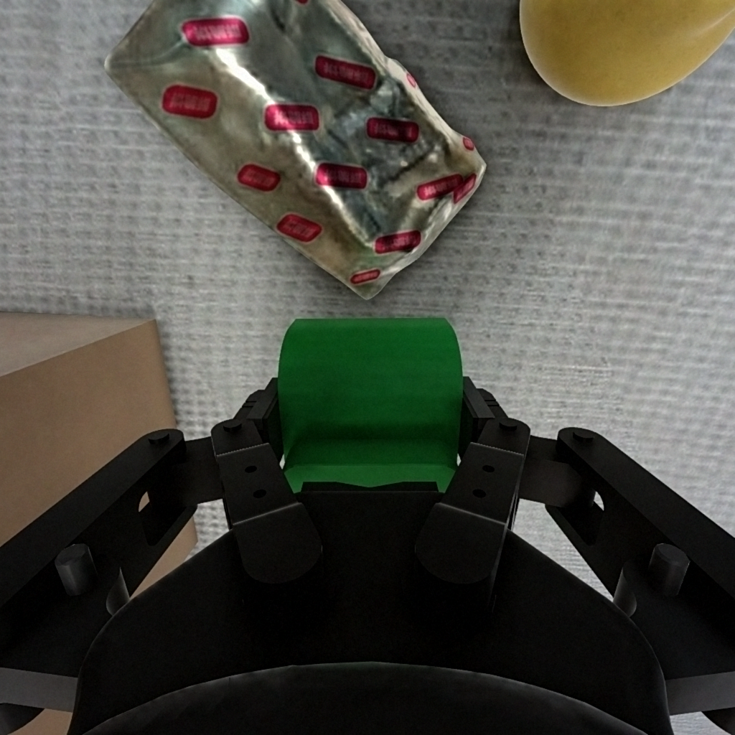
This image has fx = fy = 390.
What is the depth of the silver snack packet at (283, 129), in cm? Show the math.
Real size ≈ 8.9 cm
Endpoints: (222, 191), (373, 40)
Size in the image = √((373 - 222)² + (191 - 40)²) = 214 px
Depth = focal length × real size / size in the image = 390 × 8.9 / 214 = 16.2 cm
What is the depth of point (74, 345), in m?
0.166
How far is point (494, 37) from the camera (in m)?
0.173
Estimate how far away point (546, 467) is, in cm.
10.3
